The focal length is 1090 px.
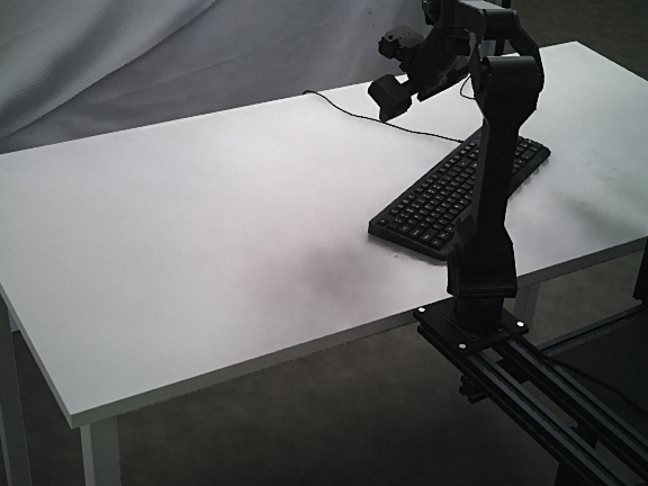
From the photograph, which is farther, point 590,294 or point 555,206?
point 590,294

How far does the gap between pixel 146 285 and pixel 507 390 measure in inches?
21.67

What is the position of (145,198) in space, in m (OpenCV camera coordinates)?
(-0.297, -0.074, 1.815)

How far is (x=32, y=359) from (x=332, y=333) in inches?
50.90

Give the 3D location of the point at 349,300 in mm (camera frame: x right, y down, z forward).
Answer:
(37, 85, 1604)

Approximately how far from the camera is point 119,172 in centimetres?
188.2

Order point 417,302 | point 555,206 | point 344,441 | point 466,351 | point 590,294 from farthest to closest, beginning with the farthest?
point 590,294, point 344,441, point 555,206, point 417,302, point 466,351

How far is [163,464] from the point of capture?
92.19 inches

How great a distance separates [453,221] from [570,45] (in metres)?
0.884

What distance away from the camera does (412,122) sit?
82.76 inches

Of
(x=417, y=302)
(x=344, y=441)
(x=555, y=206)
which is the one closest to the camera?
(x=417, y=302)

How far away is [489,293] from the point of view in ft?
4.890

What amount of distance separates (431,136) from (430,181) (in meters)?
0.220

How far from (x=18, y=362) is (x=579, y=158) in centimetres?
140.6

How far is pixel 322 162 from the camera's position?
1949 millimetres

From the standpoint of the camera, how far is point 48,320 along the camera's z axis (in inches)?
60.21

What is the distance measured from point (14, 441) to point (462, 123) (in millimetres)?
1088

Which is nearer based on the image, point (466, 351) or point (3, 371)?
point (466, 351)

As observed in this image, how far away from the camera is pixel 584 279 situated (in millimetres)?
3012

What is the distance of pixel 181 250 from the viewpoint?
1.692 meters

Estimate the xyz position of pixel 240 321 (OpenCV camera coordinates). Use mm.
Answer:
(-119, 111, 1550)

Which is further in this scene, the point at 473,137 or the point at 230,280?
the point at 473,137

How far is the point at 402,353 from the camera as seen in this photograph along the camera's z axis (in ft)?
8.852
